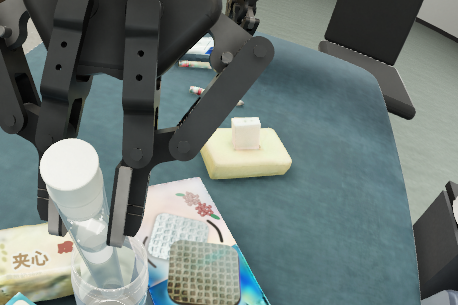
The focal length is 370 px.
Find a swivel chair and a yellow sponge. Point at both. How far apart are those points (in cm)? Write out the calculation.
Swivel chair: at (393, 8), depth ≈ 136.5 cm
Yellow sponge: at (221, 161), depth ≈ 44.2 cm
Difference in the image plane ≈ 124.3 cm
Depth difference = 136.5 − 44.2 = 92.3 cm
Distance = √(difference in the image plane² + depth difference²) = √(124.3² + 92.3²) = 154.8 cm
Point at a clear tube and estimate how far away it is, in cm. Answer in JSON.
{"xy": [84, 219], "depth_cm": 13.3}
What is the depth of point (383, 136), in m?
0.605
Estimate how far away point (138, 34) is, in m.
0.125
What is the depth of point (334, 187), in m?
0.488
